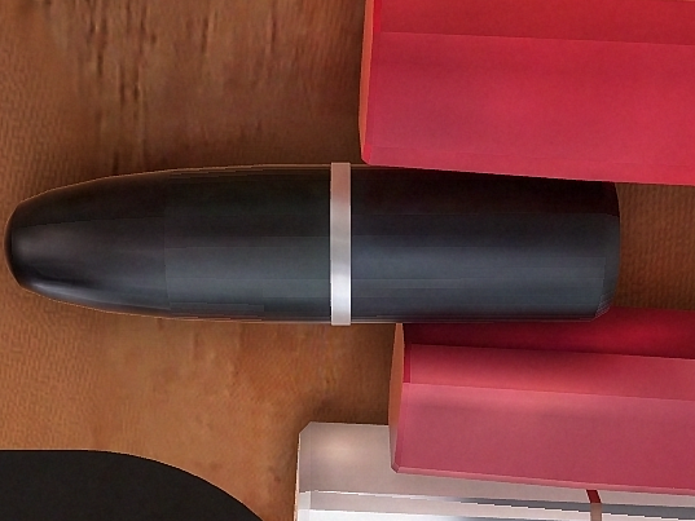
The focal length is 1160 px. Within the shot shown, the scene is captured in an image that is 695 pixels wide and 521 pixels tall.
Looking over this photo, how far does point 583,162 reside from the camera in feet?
0.432

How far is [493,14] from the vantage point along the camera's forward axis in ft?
0.413

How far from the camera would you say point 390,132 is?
0.130 m

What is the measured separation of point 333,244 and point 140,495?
112 millimetres

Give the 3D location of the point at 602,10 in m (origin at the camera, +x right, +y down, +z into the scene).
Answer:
(0.027, -0.027, 0.127)

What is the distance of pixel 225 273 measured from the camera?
0.139m

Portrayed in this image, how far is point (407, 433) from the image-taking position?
14.8 centimetres

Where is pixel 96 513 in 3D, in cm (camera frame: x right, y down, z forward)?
(-0.6, 0.6, 2.5)

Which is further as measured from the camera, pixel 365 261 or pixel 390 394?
pixel 390 394

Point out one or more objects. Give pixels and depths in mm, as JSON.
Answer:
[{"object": "red lipstick tube", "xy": [507, 92], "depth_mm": 128}]

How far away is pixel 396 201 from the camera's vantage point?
0.457ft

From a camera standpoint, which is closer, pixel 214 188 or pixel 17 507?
pixel 17 507

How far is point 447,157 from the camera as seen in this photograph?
13.2 centimetres

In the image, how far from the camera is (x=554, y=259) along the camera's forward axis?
138 millimetres

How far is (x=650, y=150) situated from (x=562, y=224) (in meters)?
0.014
